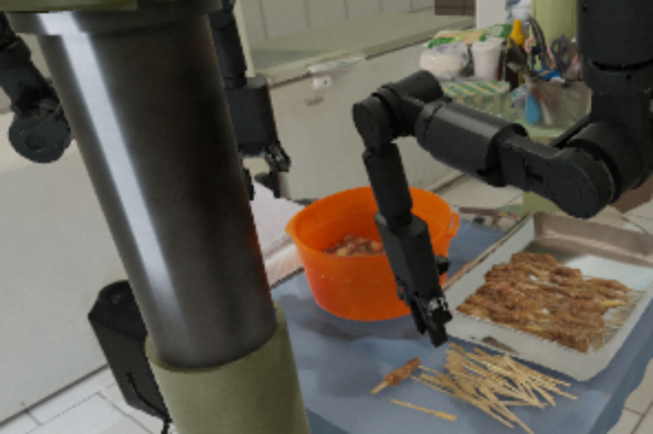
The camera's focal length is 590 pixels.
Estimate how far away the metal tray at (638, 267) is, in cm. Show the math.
Physical span ≈ 31.7 cm
Opposite edges: (474, 256), (641, 314)
Span in the image = √((641 − 474)² + (314 − 256)²) = 177 px
Distance = focal length × physical span / span in the image = 590 × 31.7 / 177 = 105.7 cm
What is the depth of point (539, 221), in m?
1.273
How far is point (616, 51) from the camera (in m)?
0.433
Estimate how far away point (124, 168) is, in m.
0.498
